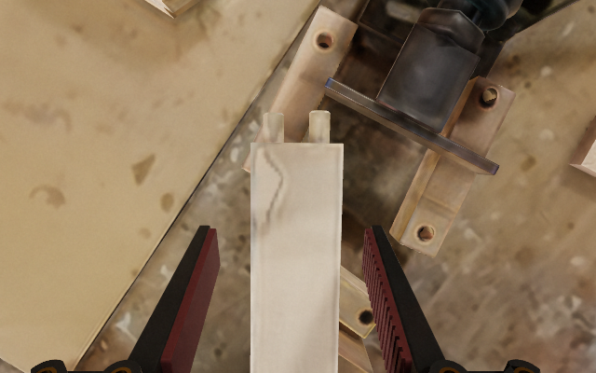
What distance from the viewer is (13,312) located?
0.269m

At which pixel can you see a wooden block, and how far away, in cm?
(422, 216), 23.5 cm

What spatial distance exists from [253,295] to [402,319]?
8.3cm

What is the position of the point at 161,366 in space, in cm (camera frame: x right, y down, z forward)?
(-4.0, 5.2, 11.1)

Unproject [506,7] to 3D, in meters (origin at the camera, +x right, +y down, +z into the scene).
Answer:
(0.102, -0.087, 0.188)

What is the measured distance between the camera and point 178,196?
261 millimetres

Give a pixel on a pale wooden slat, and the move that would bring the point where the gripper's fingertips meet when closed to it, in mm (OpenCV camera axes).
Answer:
[293, 193], offset (1, -22, -2)

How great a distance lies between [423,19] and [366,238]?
11.6 centimetres

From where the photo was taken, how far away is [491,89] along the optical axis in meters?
0.228

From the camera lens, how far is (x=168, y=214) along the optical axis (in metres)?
0.262

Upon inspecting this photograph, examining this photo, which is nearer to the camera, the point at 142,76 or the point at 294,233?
the point at 294,233

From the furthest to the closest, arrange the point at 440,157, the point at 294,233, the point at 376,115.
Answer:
1. the point at 440,157
2. the point at 376,115
3. the point at 294,233

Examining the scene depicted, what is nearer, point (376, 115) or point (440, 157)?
point (376, 115)

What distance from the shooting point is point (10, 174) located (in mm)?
259

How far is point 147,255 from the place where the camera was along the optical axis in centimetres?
26.5

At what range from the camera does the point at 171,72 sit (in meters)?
0.252

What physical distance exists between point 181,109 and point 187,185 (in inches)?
1.98

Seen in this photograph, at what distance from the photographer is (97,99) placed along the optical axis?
254 mm

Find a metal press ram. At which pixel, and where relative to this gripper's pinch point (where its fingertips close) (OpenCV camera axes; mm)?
(409, 102), offset (60, -68, 13)

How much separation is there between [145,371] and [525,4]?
0.818ft
